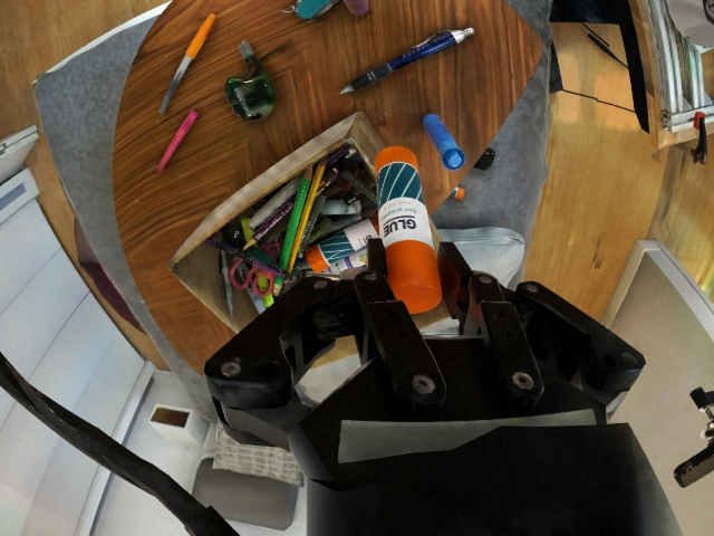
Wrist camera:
The blue pen located at (446, 40) sits 10.1in from the camera.
The green pencil located at (302, 184) sits 11.7in from the camera.
The cardboard box located at (199, 260) sits 14.1in from the camera.
The orange glue stick located at (394, 201) sits 6.9in from the camera.
Pixel (182, 79) sits 11.8in from the camera.
Pixel (362, 287) sits 4.6in from the camera.
